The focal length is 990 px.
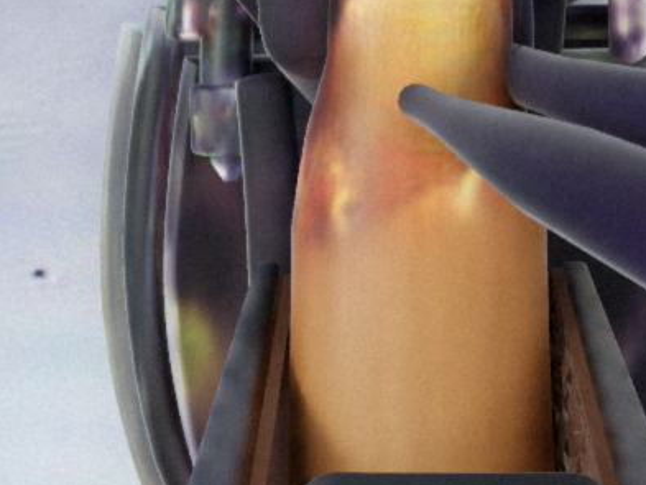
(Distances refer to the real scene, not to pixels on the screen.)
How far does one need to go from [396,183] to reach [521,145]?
53mm

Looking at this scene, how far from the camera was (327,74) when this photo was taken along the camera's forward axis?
5.57 inches

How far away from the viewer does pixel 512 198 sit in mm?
81

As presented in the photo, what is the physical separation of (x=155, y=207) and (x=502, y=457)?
0.146 m

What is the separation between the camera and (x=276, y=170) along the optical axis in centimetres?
18.2

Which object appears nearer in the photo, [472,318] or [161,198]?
[472,318]

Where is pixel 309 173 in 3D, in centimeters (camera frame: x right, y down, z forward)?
(-0.2, -1.0, 14.1)

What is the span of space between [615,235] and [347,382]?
0.079 meters

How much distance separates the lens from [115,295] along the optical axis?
0.271 meters

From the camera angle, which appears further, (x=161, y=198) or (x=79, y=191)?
(x=79, y=191)

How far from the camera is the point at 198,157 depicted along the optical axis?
23.4 cm

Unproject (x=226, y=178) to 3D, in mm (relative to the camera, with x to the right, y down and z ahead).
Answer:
(-22, -15, 232)

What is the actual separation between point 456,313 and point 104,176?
15.8cm

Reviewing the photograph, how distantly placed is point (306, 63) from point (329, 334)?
1.68 inches

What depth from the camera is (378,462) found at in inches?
5.34

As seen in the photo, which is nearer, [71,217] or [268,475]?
[268,475]

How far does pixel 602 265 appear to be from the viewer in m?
0.224

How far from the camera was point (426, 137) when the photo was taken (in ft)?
0.440

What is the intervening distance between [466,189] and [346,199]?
0.054 ft

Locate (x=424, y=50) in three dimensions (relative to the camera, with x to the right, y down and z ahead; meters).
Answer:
(0.014, -0.027, 0.136)

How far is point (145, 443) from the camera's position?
0.896ft

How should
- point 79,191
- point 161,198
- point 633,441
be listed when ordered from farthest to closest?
point 79,191, point 161,198, point 633,441

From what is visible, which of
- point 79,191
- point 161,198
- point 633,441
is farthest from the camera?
point 79,191
